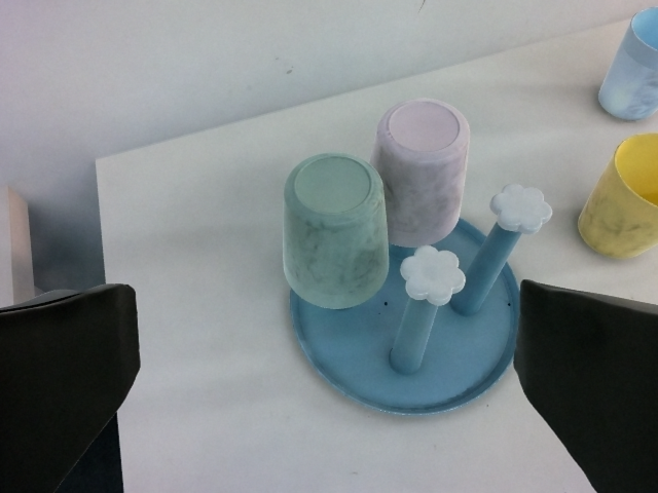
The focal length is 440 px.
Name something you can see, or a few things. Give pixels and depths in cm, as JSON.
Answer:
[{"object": "green cup", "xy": [349, 236], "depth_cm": 23.9}]

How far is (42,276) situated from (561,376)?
2.131 feet

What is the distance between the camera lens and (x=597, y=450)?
7.2cm

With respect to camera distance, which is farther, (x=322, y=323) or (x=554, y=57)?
(x=554, y=57)

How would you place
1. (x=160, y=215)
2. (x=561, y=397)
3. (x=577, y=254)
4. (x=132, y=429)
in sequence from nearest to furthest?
(x=561, y=397) → (x=132, y=429) → (x=577, y=254) → (x=160, y=215)

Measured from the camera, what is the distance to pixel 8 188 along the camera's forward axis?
0.441 m

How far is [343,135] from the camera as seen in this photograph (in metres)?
0.455

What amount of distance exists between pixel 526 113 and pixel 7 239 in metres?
0.529

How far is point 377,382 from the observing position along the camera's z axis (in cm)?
32.5

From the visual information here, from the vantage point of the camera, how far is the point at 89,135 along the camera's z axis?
0.425 m

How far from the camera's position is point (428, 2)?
427 millimetres

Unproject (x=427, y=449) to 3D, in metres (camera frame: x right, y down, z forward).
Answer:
(0.068, 0.141, 0.303)

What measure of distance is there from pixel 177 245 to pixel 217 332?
0.308 ft

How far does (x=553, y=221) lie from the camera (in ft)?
1.291

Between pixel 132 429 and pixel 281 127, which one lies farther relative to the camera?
pixel 281 127

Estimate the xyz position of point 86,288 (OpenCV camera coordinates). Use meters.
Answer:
(-0.348, 0.060, 0.629)

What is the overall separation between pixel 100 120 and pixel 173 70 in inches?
3.46

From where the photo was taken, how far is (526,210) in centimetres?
23.8
